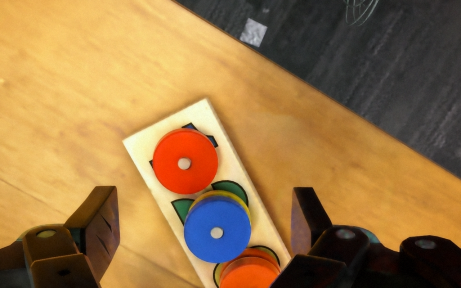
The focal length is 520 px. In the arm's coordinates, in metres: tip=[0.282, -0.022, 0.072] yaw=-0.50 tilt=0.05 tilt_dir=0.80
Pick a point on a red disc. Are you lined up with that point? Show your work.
Red disc: pixel (191, 140)
Where the gripper would land: (212, 135)
Error right in the image ≈ -0.011 m
Error up in the image ≈ 0.000 m
Image right, in the arm's axes = (cos(yaw), sin(yaw)) = (cos(-0.50), sin(-0.50)) = (0.878, -0.479)
Image up, in the arm's axes = (-sin(yaw), cos(yaw)) = (0.479, 0.878)
Move = error right * image right + error up * image up = -0.011 * (0.878, -0.479) + 0.000 * (0.479, 0.878) = (-0.010, 0.005) m
New position = tip + move = (0.282, -0.022) + (-0.010, 0.005) = (0.272, -0.017) m
Distance to move = sqrt((-0.010)^2 + 0.005^2) = 0.011 m
Lined up (within 0.02 m)? 0.011 < 0.02, so yes
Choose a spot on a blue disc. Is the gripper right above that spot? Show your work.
Blue disc: pixel (234, 230)
Where the gripper would land: (212, 135)
Error right in the image ≈ 0.013 m
Error up in the image ≈ -0.049 m
Image right, in the arm's axes = (cos(yaw), sin(yaw)) = (cos(-0.50), sin(-0.50)) = (0.878, -0.479)
Image up, in the arm's axes = (-sin(yaw), cos(yaw)) = (0.479, 0.878)
Move = error right * image right + error up * image up = 0.013 * (0.878, -0.479) + (-0.049) * (0.479, 0.878) = (-0.012, -0.049) m
New position = tip + move = (0.282, -0.022) + (-0.012, -0.049) = (0.270, -0.071) m
Distance to move = sqrt((-0.012)^2 + (-0.049)^2) = 0.050 m
Lined up (within 0.02 m)? 0.050 >= 0.02, so no
